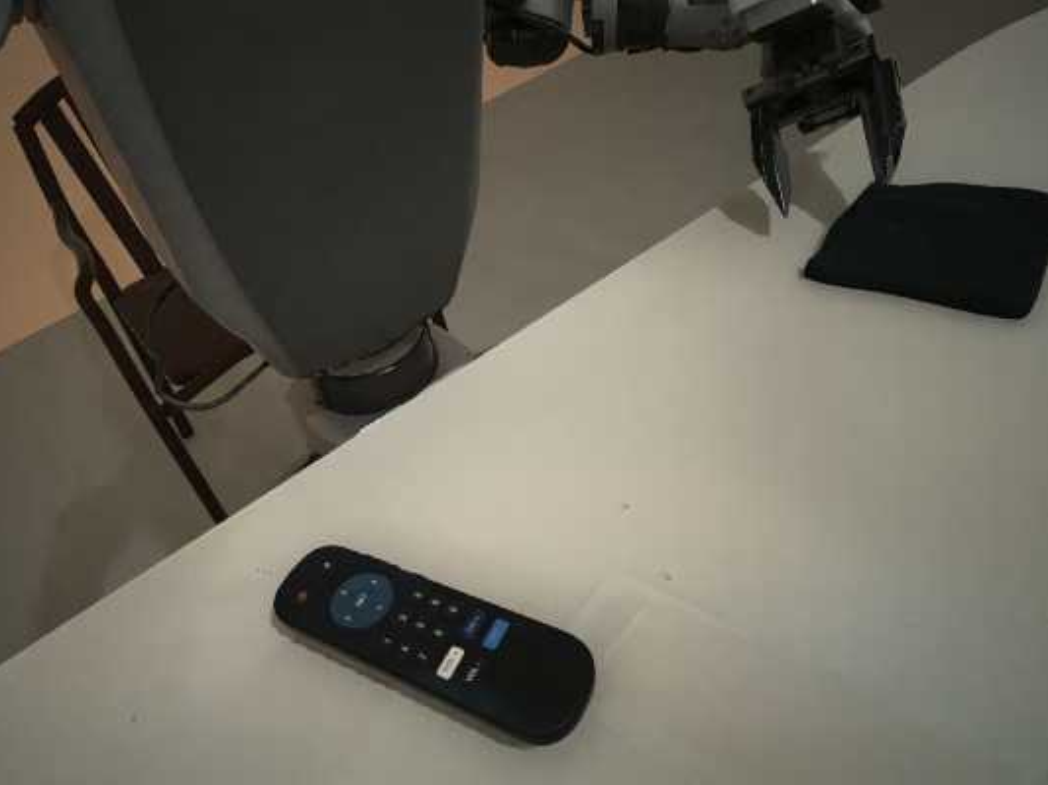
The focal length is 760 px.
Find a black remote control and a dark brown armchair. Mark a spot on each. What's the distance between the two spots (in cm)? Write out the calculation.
Black remote control: at (466, 664), depth ~ 27.8 cm
Dark brown armchair: at (77, 154), depth ~ 144.1 cm
Gap across the image ~ 88.0 cm
Depth gap = 144.1 - 27.8 = 116.3 cm
Total distance = sqrt(gap across the image**2 + depth gap**2) = sqrt(88.0**2 + 116.3**2) = 145.8 cm
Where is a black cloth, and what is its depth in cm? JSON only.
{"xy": [946, 262], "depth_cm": 39.5}
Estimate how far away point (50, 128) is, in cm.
140.9
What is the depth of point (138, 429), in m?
1.916
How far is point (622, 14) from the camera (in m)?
0.531
